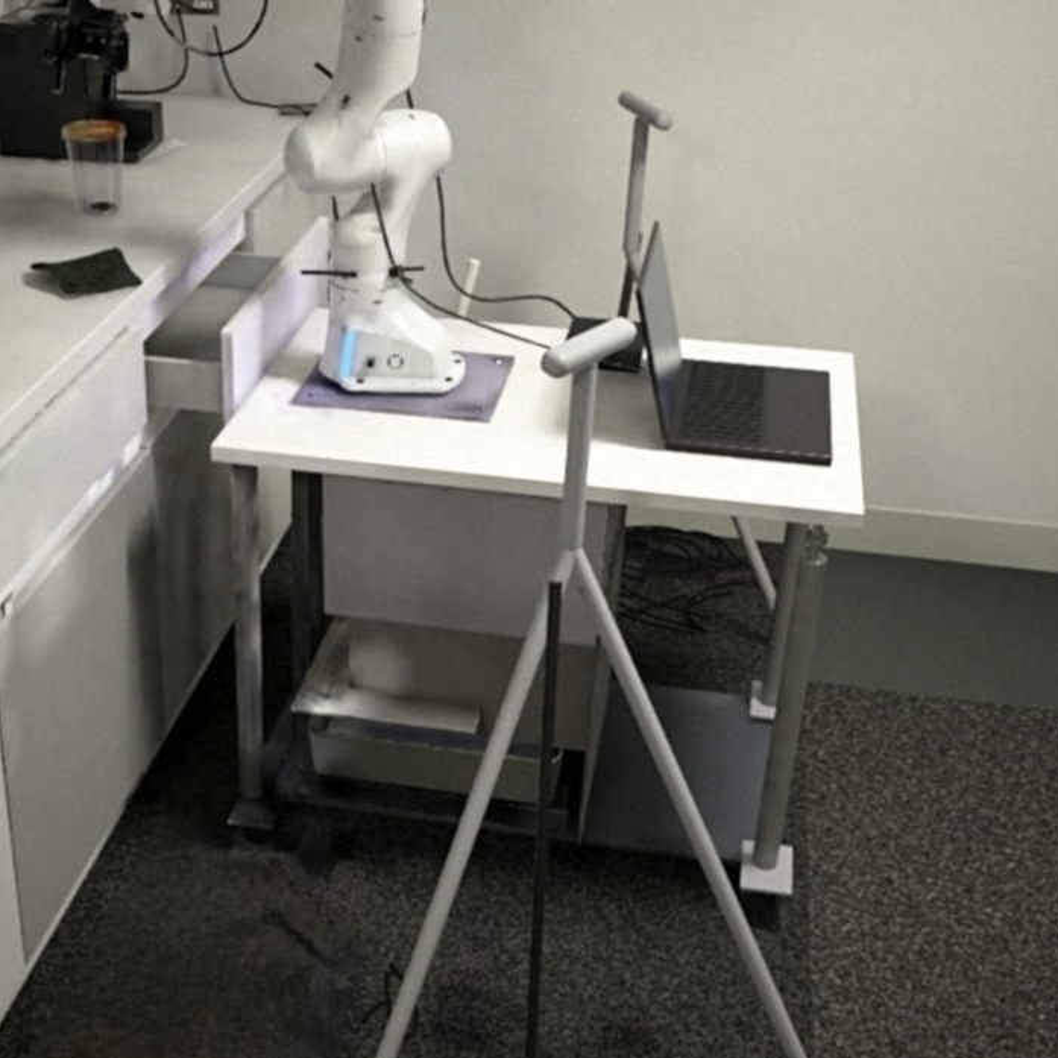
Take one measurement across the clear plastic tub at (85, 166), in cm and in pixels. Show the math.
Physical size ~ 13.1 cm
Opposite edges: (94, 136), (94, 215)
Apparent size = 215 - 136 = 79 px
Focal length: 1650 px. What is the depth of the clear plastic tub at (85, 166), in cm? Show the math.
Depth = focal length * physical size / apparent size = 1650 * 13.1 / 79 = 273.6 cm
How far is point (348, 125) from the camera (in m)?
2.302
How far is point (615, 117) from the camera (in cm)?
334.1
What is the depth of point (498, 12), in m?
3.295
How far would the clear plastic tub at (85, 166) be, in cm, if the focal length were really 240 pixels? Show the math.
Depth = focal length * physical size / apparent size = 240 * 13.1 / 79 = 39.8 cm
